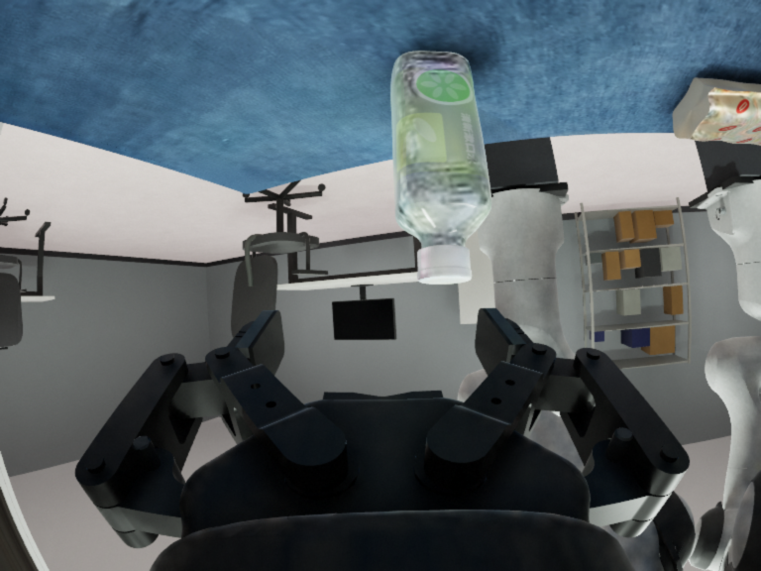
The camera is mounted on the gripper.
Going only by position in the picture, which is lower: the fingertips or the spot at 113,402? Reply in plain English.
In the picture, the spot at 113,402 appears lower than the fingertips.
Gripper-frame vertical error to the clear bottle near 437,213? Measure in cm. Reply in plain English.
For the arm to point straight at the clear bottle near 437,213, its up/down shift in the gripper frame is 4.5 cm up.
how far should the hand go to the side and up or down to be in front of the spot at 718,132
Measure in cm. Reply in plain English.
Aiming the tool tip at the spot at 718,132 without moving forward requires 28.7 cm to the right and 13.5 cm up.
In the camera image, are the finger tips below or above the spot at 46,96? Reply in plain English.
In the camera image, the finger tips are below the spot at 46,96.
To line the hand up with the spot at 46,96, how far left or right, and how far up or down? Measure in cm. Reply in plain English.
The end effector points straight at the spot at 46,96 after shifting 25.0 cm to the left and 15.5 cm up.
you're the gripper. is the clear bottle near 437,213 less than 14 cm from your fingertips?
Yes.
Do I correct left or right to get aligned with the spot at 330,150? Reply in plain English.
The lateral correction needed for the spot at 330,150 is to the left.
